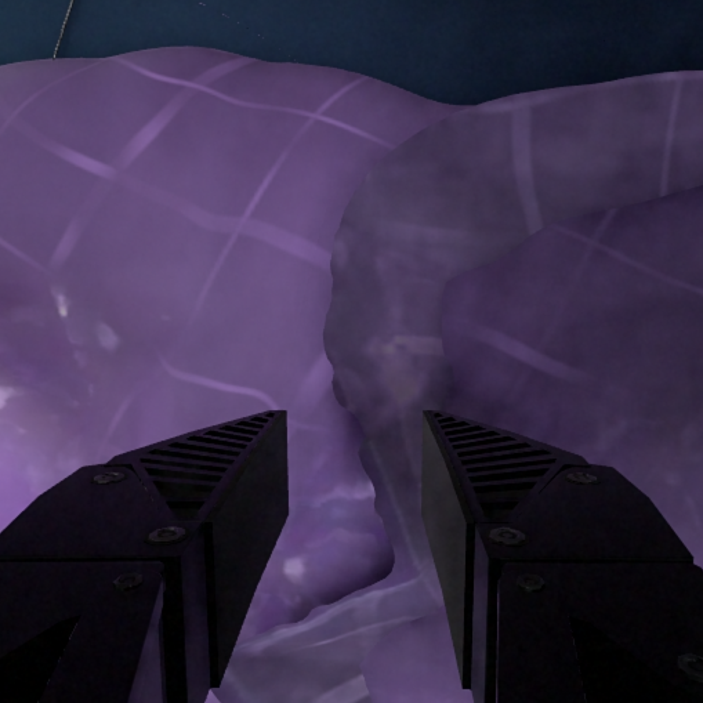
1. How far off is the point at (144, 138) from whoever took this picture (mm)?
184 mm.
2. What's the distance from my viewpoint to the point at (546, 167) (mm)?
154 mm.
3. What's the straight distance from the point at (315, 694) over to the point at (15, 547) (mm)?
120 mm.
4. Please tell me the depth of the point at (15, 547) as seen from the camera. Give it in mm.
69 mm.
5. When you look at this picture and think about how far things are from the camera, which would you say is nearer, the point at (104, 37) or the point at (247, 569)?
The point at (247, 569).
